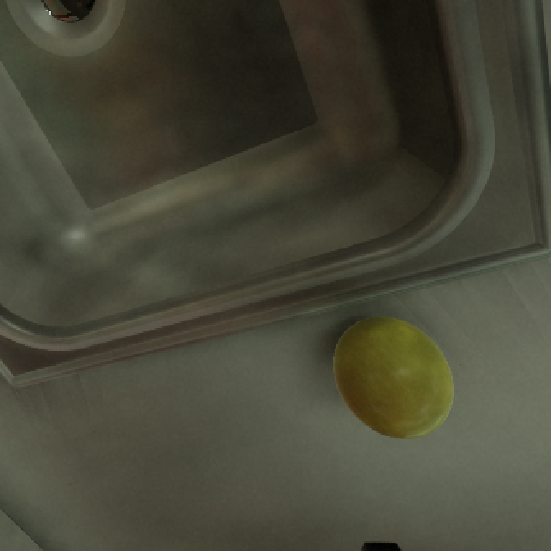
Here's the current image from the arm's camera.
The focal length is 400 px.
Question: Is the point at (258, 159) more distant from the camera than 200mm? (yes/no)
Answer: Yes

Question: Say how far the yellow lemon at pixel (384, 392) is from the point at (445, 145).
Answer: 128mm

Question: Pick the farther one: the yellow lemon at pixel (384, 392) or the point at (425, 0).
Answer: The yellow lemon at pixel (384, 392)

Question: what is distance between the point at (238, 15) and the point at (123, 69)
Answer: 92mm

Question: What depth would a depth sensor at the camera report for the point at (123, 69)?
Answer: 259mm

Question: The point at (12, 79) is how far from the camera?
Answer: 249mm

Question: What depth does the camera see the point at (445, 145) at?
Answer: 226mm

